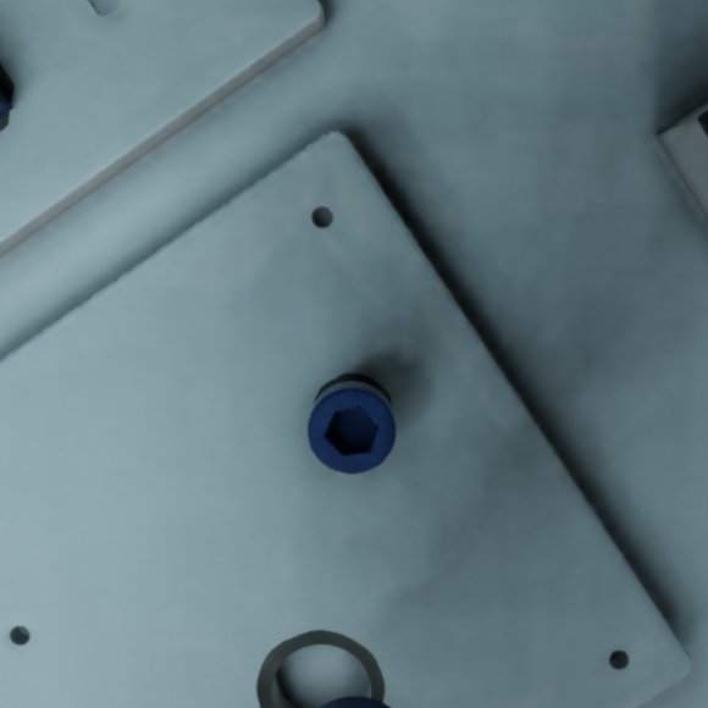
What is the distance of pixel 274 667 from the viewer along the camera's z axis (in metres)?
0.158

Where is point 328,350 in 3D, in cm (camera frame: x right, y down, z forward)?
(-0.4, 0.0, 15.3)

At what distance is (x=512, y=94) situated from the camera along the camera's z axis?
0.157 metres

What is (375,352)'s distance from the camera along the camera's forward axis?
15.3 centimetres

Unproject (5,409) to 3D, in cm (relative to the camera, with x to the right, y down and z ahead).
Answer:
(-5.8, 0.9, 15.4)

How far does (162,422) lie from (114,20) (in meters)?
0.064

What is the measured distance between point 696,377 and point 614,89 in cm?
5.1

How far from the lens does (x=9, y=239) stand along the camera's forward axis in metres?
0.153

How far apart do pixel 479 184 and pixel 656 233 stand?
31 mm

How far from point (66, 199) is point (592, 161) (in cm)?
8.7

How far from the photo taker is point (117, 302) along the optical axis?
0.152 meters

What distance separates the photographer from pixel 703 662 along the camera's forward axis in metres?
0.166

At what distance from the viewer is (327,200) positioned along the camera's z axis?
15.0 centimetres

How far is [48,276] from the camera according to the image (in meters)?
0.161
